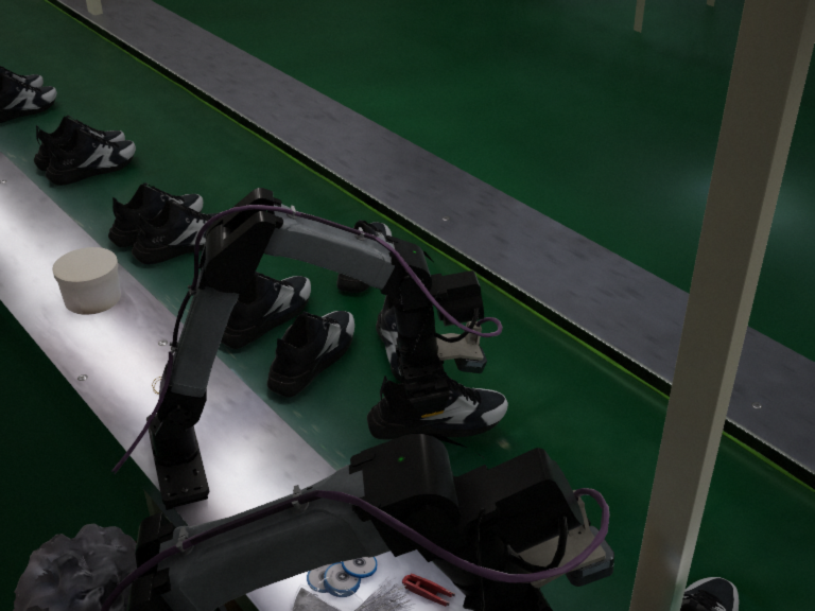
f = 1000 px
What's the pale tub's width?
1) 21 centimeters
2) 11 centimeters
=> 2
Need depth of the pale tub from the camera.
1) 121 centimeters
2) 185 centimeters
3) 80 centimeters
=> 2
